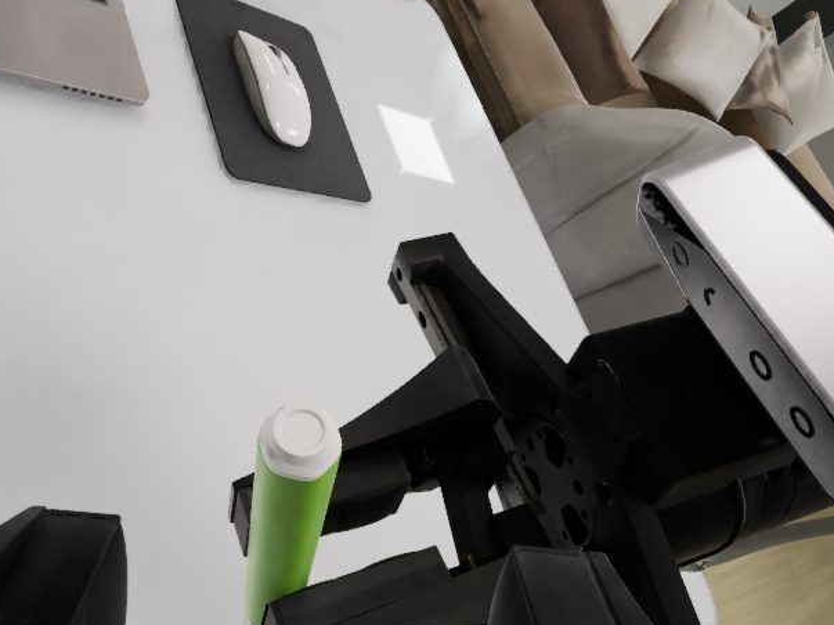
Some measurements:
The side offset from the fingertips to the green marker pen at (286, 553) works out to 0.7 cm to the left.
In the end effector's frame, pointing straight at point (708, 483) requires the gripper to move down.
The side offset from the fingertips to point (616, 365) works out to 6.8 cm to the right.
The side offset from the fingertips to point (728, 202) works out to 8.3 cm to the right.
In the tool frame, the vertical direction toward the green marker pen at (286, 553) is down.
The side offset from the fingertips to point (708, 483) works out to 8.9 cm to the right.
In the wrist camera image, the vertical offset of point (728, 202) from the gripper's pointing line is 4.2 cm up.
